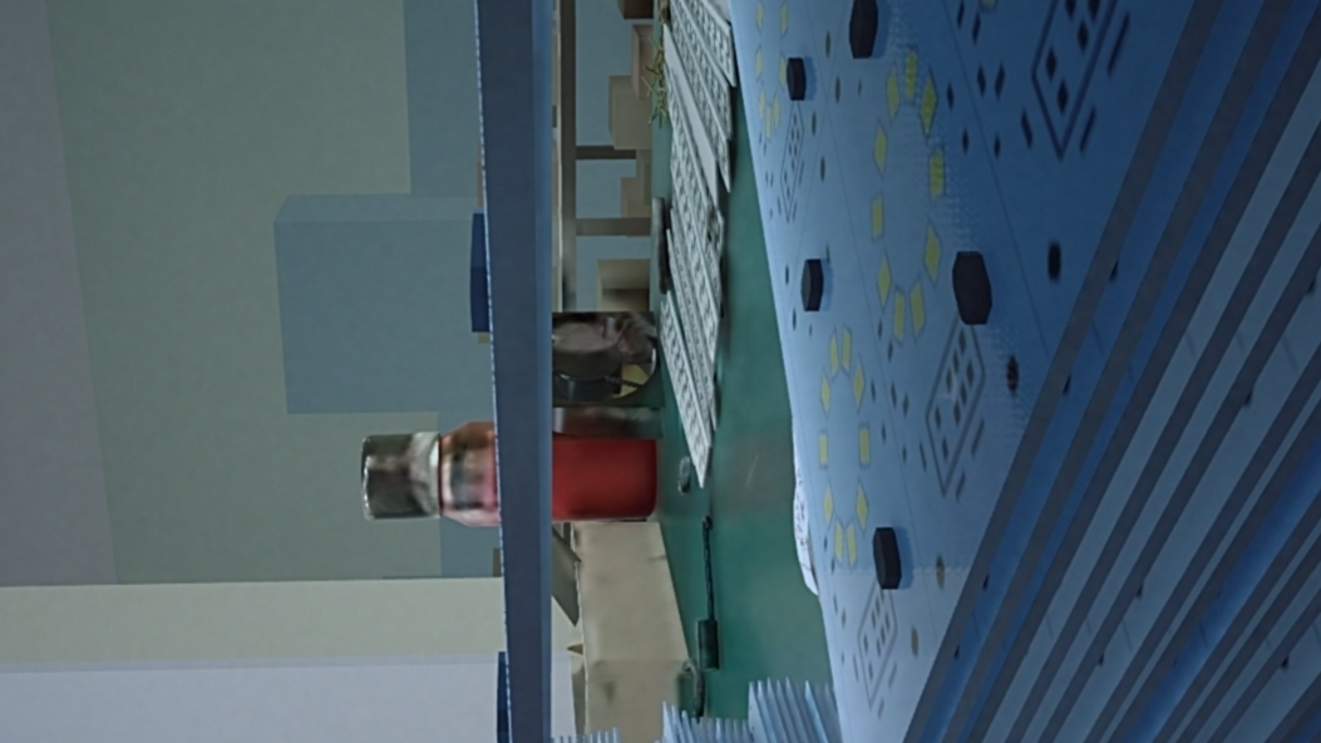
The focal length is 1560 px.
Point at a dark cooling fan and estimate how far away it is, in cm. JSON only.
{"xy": [596, 382], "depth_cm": 123.7}
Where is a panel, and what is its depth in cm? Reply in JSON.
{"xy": [518, 347], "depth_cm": 4.4}
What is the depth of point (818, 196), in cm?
15.6
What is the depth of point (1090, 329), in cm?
9.0
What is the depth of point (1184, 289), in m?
0.084
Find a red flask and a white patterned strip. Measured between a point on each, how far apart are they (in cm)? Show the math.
Red flask: pixel (440, 475), depth ≈ 129.3 cm
White patterned strip: pixel (683, 359), depth ≈ 104.6 cm
Offset across the image ≈ 20.1 cm
Depth offset = 129.3 - 104.6 = 24.7 cm
Straight-line distance = √(offset across the image² + depth offset²) = √(20.1² + 24.7²) = 31.8 cm
